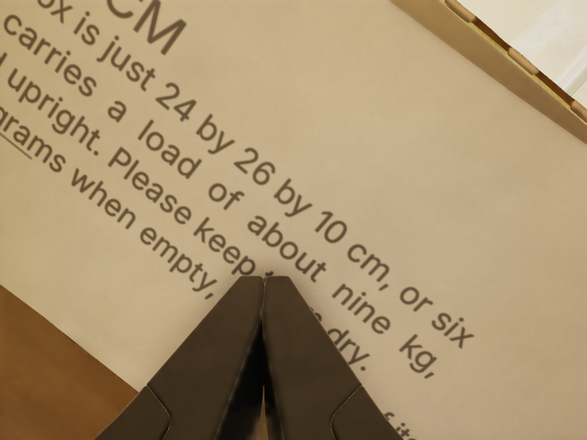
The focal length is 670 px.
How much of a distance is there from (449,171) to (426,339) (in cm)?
3.0

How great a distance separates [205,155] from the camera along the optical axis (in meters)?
0.117

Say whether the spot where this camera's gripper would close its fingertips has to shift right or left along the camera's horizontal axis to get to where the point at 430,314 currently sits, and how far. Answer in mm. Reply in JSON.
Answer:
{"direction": "right", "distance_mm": 29}

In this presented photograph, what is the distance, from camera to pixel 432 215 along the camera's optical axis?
113 millimetres

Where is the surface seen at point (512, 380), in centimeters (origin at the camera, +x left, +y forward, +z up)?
(-3.9, 11.9, -2.8)

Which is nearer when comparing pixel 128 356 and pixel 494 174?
pixel 494 174

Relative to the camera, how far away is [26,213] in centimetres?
12.6

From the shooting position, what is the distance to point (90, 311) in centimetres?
13.0

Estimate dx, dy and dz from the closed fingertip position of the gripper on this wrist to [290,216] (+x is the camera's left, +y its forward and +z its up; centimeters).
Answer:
(-0.5, 0.1, 1.5)

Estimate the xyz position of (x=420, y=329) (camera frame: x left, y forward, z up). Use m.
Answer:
(-0.023, 0.119, -0.019)

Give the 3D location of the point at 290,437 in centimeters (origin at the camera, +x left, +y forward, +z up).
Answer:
(0.0, 7.3, -2.4)

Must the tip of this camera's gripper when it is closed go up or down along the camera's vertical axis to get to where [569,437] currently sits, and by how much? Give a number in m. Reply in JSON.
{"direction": "down", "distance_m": 0.025}

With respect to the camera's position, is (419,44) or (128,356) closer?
(419,44)

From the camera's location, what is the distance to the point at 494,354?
11.8 centimetres

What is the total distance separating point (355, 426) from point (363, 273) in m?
0.046

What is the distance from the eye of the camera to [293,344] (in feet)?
0.300

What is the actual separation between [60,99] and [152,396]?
0.062 metres

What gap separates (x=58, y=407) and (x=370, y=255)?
0.435 feet

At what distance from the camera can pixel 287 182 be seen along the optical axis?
0.381 feet

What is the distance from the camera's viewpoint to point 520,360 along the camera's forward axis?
0.117 metres

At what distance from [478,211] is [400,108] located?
21mm

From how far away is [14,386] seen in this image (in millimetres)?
208

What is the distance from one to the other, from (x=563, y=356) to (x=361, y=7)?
0.068 m

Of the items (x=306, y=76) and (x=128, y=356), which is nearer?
(x=306, y=76)

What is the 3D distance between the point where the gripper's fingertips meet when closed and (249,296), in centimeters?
1.3
